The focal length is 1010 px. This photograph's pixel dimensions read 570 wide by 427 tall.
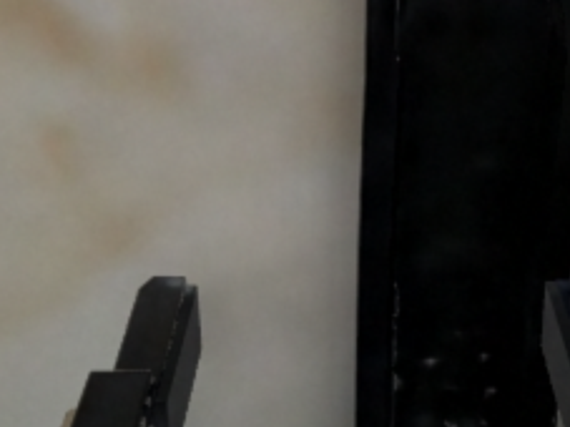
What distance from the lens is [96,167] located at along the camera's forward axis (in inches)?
8.95

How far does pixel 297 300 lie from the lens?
0.785 feet

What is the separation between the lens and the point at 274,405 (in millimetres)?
253

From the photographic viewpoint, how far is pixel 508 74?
19.7 cm

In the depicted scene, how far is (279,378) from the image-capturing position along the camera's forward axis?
24.9 cm

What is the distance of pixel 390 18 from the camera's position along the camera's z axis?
0.19 m

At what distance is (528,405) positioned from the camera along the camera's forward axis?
8.76 inches

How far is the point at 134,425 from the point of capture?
6.29 inches
